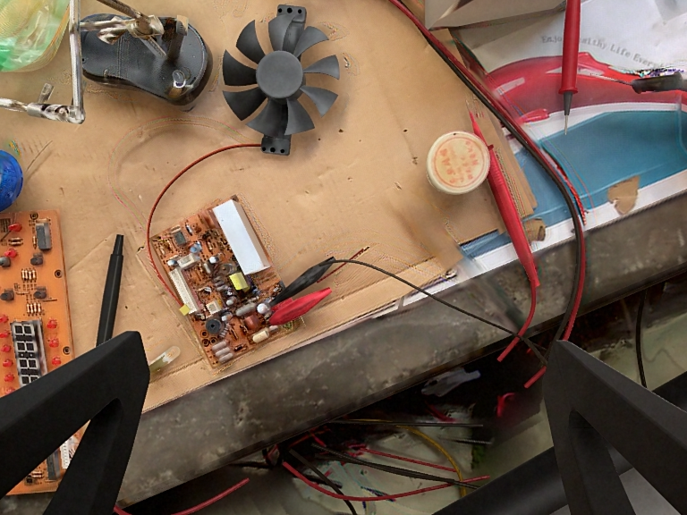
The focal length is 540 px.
(1) Could you estimate how far the small brown circuit board @ (212, 285) is from the camera (cm)? Format: JSON
Solution: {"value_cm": 41.7}
(2) Checking: how far is the dark grey fan @ (277, 128) from my camera right now (cm)? Format: JSON
Solution: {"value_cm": 40.5}
(3) What's the distance to the small round jar @ (453, 167) from the camera position (cm)? Format: JSON
Solution: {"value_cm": 37.3}
(4) please estimate depth for the spot at pixel (543, 17)
Report lengths in cm. Format: JSON
Solution: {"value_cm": 41.2}
(5) Say the depth of the spot at pixel (650, 42). Report lengths in cm. Format: JSON
Solution: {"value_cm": 41.1}
(6) Depth reading at the red multimeter probe @ (569, 47) (cm)? Format: JSON
Solution: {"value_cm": 40.3}
